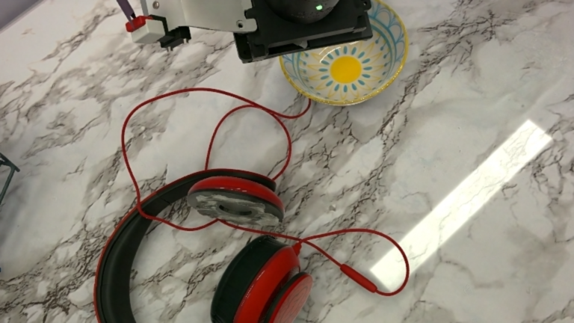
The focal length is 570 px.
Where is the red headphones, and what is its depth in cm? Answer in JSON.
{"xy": [252, 274], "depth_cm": 43.7}
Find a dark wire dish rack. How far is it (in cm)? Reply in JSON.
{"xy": [7, 162], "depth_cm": 55.7}
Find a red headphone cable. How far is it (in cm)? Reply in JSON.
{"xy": [352, 272], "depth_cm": 50.6}
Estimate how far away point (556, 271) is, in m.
0.491
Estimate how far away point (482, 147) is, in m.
0.542
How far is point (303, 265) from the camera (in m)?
0.524
